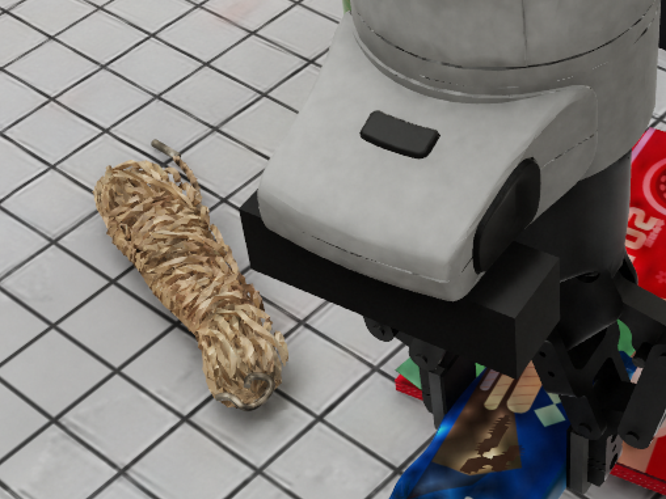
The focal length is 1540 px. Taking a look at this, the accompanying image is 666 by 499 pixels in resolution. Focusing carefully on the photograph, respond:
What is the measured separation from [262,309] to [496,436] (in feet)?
0.577

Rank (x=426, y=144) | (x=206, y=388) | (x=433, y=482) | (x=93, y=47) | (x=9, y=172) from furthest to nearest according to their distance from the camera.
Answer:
(x=93, y=47), (x=9, y=172), (x=206, y=388), (x=433, y=482), (x=426, y=144)

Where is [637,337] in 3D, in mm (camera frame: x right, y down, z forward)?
(99, 28, 495)

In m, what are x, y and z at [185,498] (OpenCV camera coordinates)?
(-0.063, 0.106, 0.664)

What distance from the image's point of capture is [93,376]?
2.361 ft

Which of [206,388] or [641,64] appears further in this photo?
[206,388]

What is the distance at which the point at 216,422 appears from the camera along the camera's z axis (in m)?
0.692

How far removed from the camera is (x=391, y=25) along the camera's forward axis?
1.338 ft

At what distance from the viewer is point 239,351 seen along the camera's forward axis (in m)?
0.689

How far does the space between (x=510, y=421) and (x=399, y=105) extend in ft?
0.631

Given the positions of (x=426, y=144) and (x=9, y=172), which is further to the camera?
(x=9, y=172)

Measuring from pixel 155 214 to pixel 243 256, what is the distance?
0.161 ft

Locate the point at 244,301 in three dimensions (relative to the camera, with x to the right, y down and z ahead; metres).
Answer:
(-0.041, 0.024, 0.712)

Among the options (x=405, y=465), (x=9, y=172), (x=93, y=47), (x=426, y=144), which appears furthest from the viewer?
(x=93, y=47)

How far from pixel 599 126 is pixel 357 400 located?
29.7 cm

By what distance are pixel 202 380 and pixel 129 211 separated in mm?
99

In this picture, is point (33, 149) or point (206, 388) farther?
point (33, 149)

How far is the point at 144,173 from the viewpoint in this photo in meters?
0.779

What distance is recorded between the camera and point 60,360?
2.391 feet

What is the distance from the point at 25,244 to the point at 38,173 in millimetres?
55

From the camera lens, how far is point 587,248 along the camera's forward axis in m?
0.465

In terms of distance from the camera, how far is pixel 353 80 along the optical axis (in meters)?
0.423

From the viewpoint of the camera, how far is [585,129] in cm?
41.4
